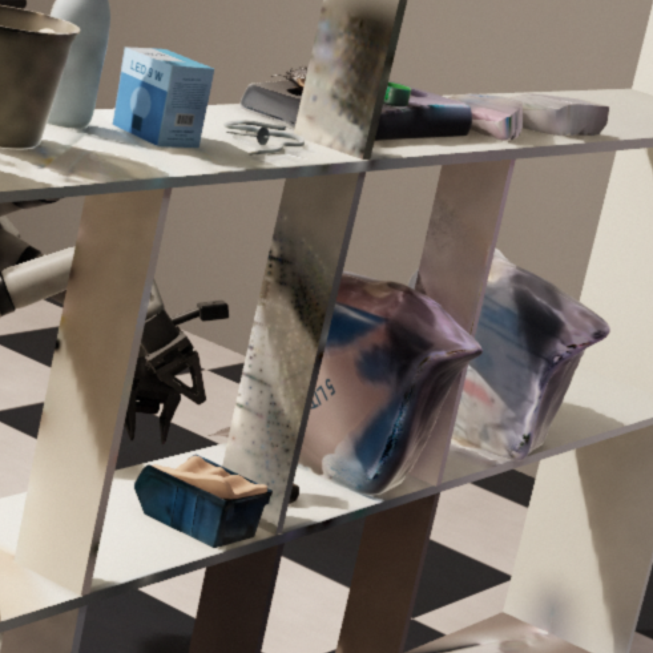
Question: How much distance separates the camera from point (338, 403)? (in m) Just the number.
Answer: 3.38

Question: Depth estimate for the grey-white packet at (541, 117), please. (in m) Just the number.
Answer: 3.49

Question: Which is the closer of the two, point (21, 84) or point (378, 347)?
Answer: point (21, 84)

Question: Order the blue cardboard box at (153, 105) and point (385, 399) by distance to the camera: which is closest?
Answer: blue cardboard box at (153, 105)

Question: Estimate the camera's range to point (252, 596). (in m) Just the number.
Answer: 3.18

Question: Depth to point (342, 229), please. (in m) Just the number.
Answer: 3.02

Question: Could you estimate how far point (289, 346) is from the camera? (in m) Just the number.
Answer: 3.09

